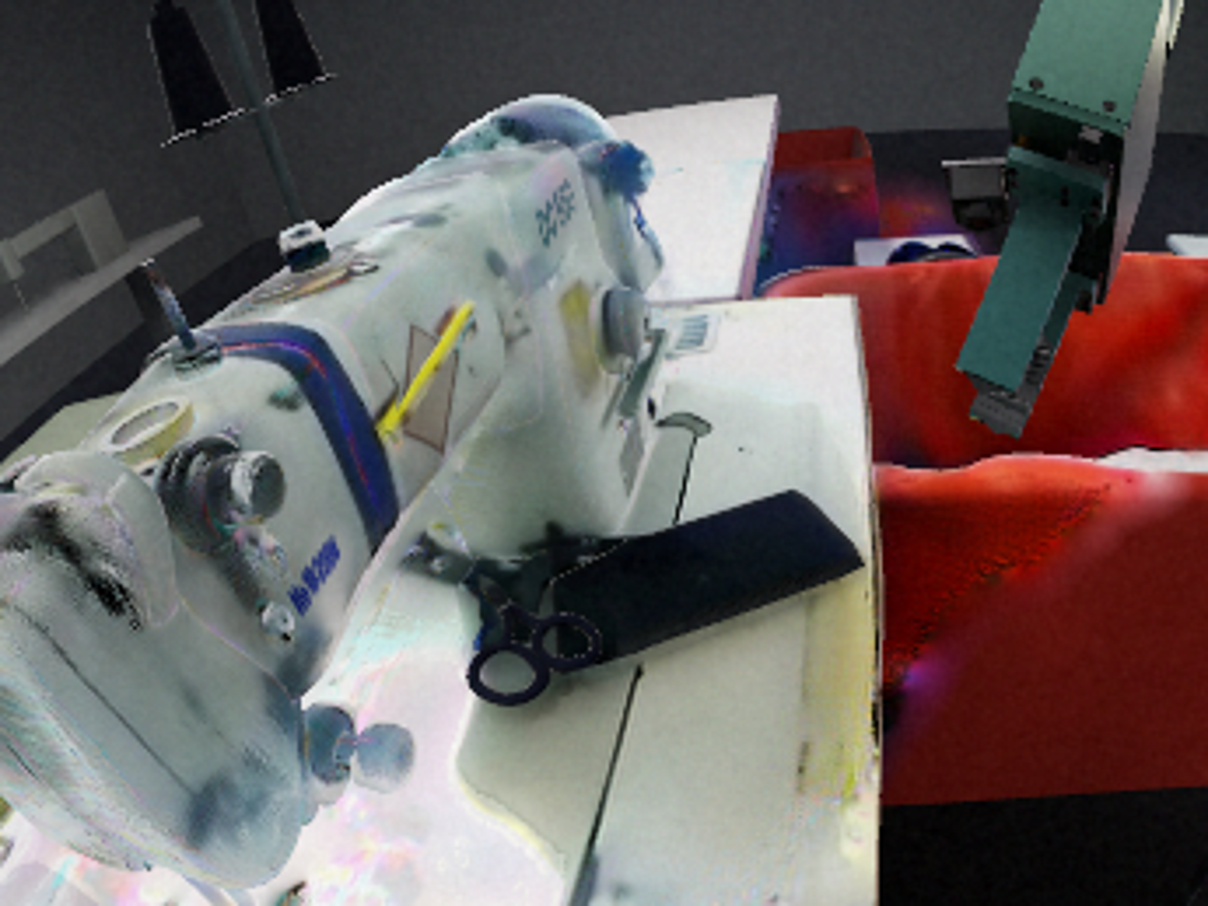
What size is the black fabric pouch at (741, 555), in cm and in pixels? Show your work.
True size ≈ 16.0 cm
Edge pixels: (578, 615), (833, 522)
Apparent size = √((833 - 578)² + (615 - 522)²) = 271 px
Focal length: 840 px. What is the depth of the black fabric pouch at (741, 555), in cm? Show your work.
Depth = focal length · true size / apparent size = 840 · 16.0 / 271 = 49.6 cm
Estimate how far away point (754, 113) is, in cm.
156.5
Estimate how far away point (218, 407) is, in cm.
23.5
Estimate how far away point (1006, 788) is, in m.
0.724
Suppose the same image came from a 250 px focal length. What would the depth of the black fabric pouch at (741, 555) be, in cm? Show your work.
Depth = focal length · true size / apparent size = 250 · 16.0 / 271 = 14.8 cm
